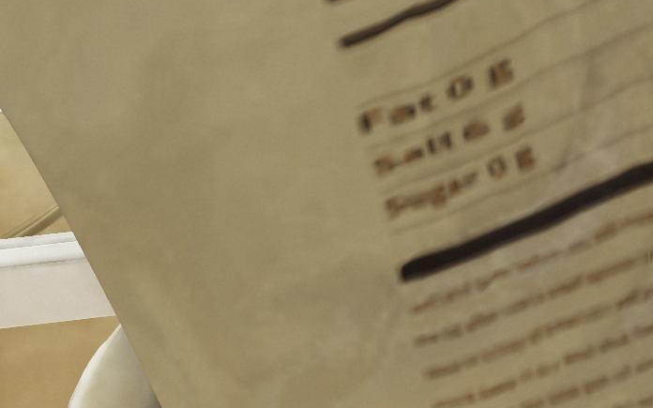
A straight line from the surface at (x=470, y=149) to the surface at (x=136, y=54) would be 4.1 centimetres long.
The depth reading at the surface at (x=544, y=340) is 22.8 centimetres.
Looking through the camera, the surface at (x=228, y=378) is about 23.4 centimetres away.
